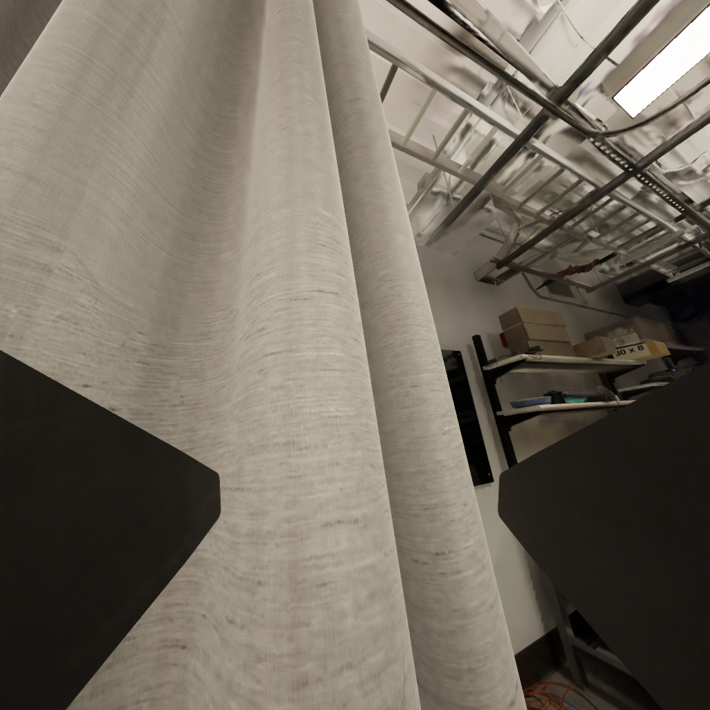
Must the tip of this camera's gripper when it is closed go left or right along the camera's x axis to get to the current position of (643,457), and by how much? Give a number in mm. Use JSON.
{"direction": "right", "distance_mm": 38}

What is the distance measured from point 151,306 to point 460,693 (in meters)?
0.34

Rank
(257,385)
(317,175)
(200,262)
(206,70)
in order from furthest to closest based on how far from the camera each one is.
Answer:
(206,70) > (200,262) > (317,175) > (257,385)

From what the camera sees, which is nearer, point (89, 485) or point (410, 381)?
point (89, 485)

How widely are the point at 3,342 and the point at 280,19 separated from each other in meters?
0.41

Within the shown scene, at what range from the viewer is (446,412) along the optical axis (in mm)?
223

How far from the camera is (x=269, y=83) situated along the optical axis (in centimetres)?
25.7

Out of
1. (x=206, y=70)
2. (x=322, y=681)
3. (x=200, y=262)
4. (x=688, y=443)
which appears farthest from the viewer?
(x=206, y=70)

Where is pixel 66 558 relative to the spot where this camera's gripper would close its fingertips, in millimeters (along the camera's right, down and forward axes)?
(-38, -10, -36)

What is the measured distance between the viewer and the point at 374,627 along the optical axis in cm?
10.8

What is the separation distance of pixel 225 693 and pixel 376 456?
0.11 meters

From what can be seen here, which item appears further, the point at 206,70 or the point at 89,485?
the point at 206,70

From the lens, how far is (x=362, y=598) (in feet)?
0.36

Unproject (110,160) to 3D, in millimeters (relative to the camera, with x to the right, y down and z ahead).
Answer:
(-171, -136, 183)

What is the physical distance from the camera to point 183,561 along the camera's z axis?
5.4cm

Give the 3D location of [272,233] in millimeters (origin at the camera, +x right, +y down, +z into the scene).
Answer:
(-57, -84, 181)

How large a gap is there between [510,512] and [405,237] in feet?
0.89

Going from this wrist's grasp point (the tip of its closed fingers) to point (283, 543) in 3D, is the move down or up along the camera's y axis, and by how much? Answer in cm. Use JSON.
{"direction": "down", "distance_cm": 4.6}

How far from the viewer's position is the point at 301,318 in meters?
0.15

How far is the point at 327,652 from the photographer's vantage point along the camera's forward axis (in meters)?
0.10

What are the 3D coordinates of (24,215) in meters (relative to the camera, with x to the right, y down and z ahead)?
(-0.178, -0.075, 0.141)

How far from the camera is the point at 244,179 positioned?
0.27 metres

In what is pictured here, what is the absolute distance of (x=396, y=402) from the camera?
0.22 meters

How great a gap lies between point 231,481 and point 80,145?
0.768 feet

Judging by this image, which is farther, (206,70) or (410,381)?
(206,70)

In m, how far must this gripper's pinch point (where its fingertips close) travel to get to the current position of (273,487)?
0.07

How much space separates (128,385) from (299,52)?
0.35 metres
